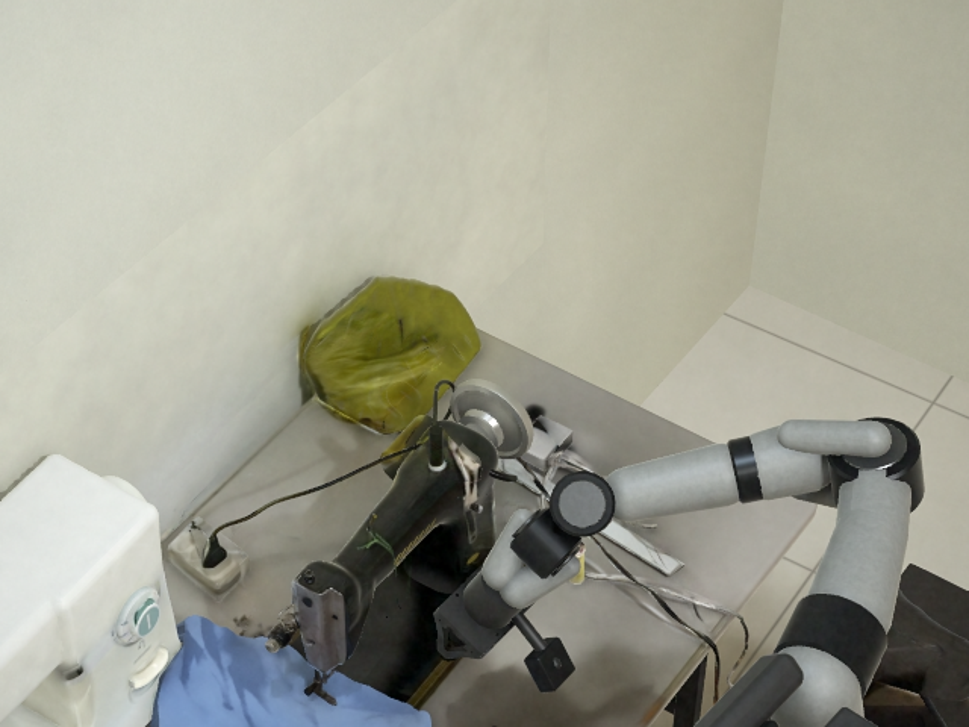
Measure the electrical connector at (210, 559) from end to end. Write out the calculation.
Actual size ≈ 9.3 cm
Endpoints: (178, 533), (238, 583)
Size in the image = √((238 − 178)² + (583 − 533)²) = 78 px
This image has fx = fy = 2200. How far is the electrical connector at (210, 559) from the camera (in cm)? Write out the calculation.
Distance = focal length × actual size / size in the image = 2200 × 9.3 / 78 = 262.3 cm
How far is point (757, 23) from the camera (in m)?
3.503
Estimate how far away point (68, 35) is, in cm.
206.3
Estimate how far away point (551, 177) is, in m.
3.091
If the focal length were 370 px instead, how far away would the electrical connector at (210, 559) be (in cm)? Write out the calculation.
Distance = focal length × actual size / size in the image = 370 × 9.3 / 78 = 44.1 cm
